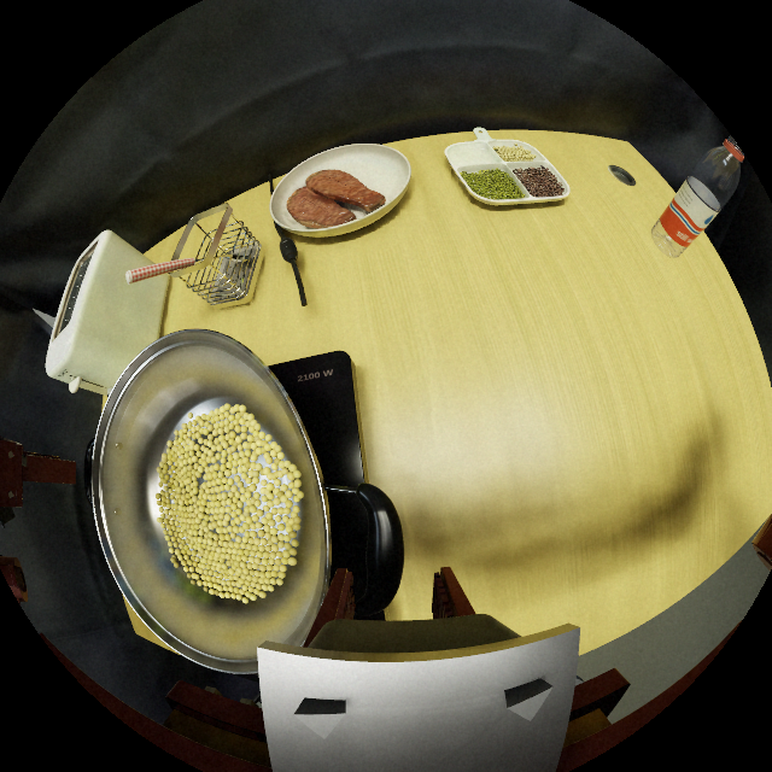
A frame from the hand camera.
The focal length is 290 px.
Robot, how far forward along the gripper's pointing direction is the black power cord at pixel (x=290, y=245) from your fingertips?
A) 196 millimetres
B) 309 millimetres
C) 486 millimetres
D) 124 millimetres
A) 196 millimetres

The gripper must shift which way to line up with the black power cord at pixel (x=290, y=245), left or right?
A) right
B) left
B) left

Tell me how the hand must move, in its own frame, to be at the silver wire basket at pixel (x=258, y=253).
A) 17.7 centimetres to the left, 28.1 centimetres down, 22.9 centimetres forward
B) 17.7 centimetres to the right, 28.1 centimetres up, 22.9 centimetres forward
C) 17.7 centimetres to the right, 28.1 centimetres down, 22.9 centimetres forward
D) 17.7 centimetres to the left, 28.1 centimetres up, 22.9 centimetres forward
D) 17.7 centimetres to the left, 28.1 centimetres up, 22.9 centimetres forward

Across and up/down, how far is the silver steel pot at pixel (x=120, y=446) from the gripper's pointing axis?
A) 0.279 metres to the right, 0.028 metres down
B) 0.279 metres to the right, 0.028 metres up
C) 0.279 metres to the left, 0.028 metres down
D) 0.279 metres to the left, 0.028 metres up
D) 0.279 metres to the left, 0.028 metres up

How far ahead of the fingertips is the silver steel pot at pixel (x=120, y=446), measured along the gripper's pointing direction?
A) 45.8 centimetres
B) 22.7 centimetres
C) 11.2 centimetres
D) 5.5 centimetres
C) 11.2 centimetres

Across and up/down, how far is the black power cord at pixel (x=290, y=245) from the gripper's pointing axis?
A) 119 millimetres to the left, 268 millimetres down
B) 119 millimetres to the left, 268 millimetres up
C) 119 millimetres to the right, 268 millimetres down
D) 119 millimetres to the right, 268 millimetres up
B) 119 millimetres to the left, 268 millimetres up

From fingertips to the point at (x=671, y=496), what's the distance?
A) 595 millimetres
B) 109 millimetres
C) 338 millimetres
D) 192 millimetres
C) 338 millimetres

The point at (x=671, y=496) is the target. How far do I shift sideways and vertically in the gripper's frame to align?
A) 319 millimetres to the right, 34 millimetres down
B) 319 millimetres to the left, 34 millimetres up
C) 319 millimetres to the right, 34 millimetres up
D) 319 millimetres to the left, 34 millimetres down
A) 319 millimetres to the right, 34 millimetres down

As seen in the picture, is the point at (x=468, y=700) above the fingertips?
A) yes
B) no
B) no

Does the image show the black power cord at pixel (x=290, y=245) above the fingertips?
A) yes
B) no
A) yes

